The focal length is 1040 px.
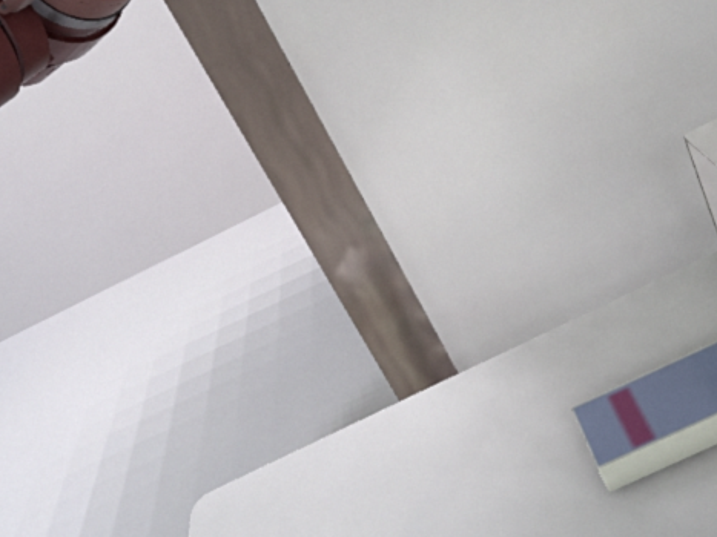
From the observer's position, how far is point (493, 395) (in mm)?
799

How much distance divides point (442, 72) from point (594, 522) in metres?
0.40

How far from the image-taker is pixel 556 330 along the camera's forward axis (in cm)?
82.9

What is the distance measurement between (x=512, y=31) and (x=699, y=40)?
16.6cm

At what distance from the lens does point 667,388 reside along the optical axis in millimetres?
677

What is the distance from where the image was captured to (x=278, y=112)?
0.86 meters

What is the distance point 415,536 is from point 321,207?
1.008ft

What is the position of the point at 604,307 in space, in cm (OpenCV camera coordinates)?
(19.7, 3.1, 82.4)

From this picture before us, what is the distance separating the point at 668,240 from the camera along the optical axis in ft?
3.14

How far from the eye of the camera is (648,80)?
887 millimetres

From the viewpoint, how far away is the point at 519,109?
88.8 cm

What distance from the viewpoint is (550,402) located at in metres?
0.76

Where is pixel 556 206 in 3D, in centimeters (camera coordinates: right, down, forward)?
(18.0, -5.6, 93.2)

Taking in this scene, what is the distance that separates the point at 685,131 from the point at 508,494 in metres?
0.40
